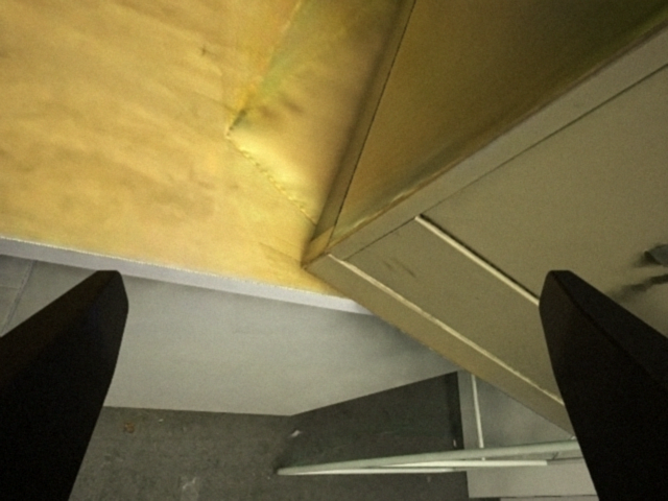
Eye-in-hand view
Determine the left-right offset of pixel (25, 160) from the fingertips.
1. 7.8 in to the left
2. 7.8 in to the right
1
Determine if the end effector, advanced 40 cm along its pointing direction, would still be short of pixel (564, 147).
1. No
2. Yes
1
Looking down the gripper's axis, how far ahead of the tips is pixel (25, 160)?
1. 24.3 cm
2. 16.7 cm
1
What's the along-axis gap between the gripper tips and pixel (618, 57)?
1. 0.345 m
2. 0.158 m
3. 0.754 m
2
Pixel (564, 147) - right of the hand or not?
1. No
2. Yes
2
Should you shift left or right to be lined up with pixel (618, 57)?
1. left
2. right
2
